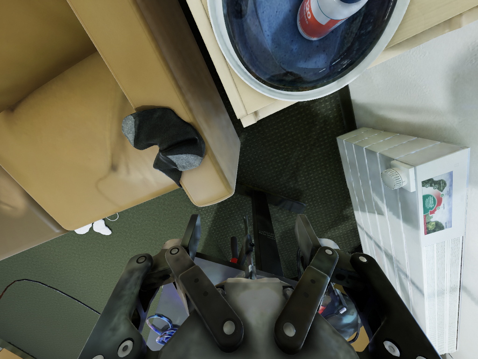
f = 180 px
To center the dark grey socks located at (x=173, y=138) on the gripper's axis, what sideways and vertical motion is required? Use millimetres. Number only. Count right and up as positive. Answer: -135, 29
L/R offset to pixel (x=253, y=57) from the tips? Use millimetres. Number only. Positive means right. Answer: 12
Approach-axis distance from fingertips to the dark grey socks, please. Use millimetres. Number only. Answer: 202
